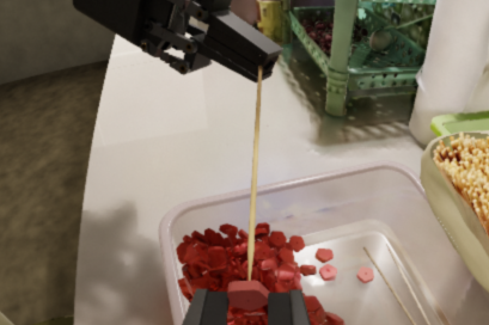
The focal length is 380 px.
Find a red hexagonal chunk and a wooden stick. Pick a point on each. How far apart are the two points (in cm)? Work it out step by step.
Red hexagonal chunk: pixel (257, 295), depth ≈ 12.9 cm
Wooden stick: pixel (254, 220), depth ≈ 16.0 cm
Difference in the image plane ≈ 2.3 cm
Depth difference = 16.0 − 12.9 = 3.1 cm
Straight-line distance = √(difference in the image plane² + depth difference²) = √(2.3² + 3.1²) = 3.9 cm
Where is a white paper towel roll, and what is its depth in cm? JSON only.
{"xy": [447, 80], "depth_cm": 40.8}
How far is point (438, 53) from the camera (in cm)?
40.1
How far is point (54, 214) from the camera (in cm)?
138.0
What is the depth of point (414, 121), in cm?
48.5
